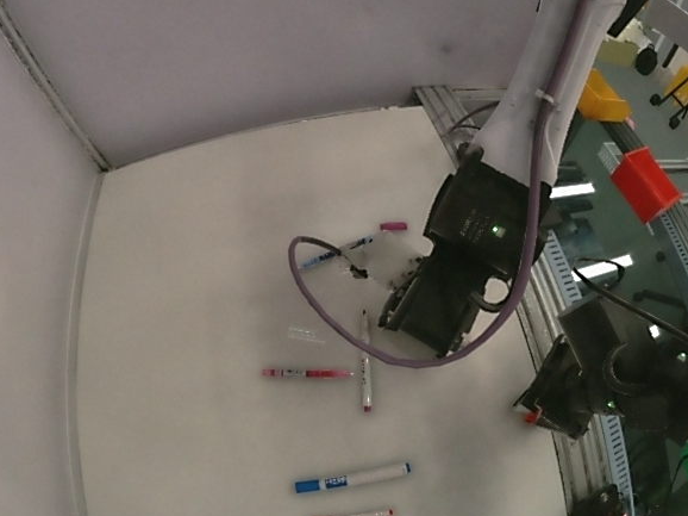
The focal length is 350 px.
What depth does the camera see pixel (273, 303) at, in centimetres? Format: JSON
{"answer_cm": 49.0}
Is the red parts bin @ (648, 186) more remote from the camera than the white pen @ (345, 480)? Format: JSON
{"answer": true}
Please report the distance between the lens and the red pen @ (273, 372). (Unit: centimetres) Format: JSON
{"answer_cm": 43.5}
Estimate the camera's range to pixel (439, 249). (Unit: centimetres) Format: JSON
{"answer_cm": 26.9}
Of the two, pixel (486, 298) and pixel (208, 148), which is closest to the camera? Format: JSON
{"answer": "pixel (486, 298)"}
